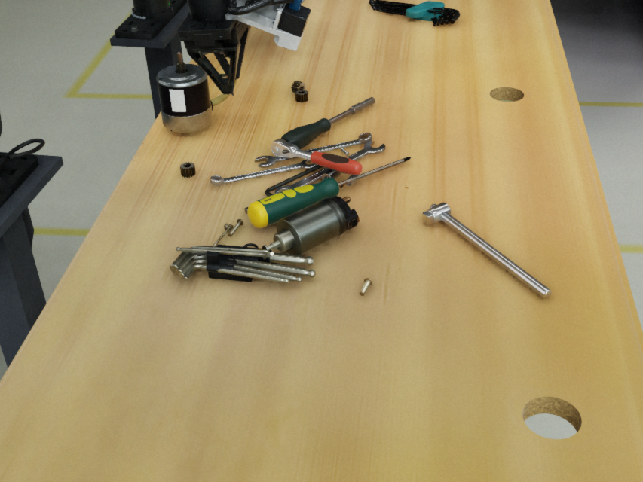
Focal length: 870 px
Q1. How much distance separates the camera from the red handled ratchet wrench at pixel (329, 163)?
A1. Depth: 107.8 cm.

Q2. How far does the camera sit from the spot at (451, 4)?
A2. 160.1 cm, roughly.

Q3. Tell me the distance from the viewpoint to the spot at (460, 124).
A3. Roughly 121.2 cm from the viewpoint.

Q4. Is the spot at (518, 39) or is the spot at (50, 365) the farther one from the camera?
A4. The more distant is the spot at (518, 39).

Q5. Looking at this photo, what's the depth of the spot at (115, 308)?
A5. Roughly 90.2 cm.

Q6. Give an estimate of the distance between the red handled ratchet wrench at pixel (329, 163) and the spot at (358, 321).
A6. My estimate is 27.2 cm.

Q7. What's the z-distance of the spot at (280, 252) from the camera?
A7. Roughly 97.4 cm.

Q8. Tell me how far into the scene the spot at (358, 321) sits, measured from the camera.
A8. Roughly 87.2 cm.

